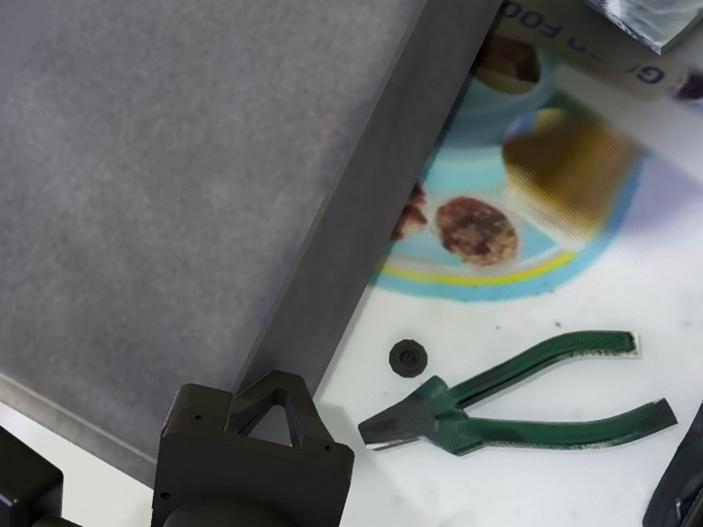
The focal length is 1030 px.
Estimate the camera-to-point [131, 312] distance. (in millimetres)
451
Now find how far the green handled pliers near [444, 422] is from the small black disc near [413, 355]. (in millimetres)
41
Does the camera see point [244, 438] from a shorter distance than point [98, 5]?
Yes
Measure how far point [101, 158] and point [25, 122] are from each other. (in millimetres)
49
